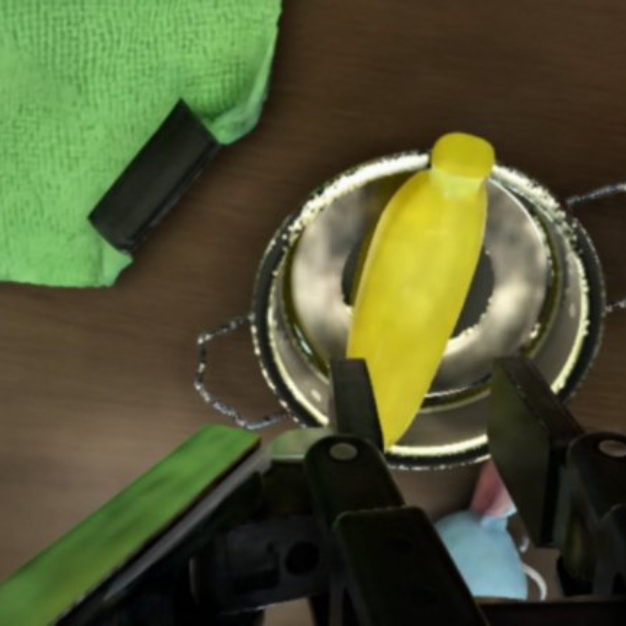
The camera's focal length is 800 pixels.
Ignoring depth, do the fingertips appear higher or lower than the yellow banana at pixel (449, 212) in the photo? Lower.
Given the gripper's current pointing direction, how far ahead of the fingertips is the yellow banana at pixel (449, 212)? 5.2 cm.
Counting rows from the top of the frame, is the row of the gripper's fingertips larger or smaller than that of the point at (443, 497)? Smaller.
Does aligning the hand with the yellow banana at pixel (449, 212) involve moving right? Yes.
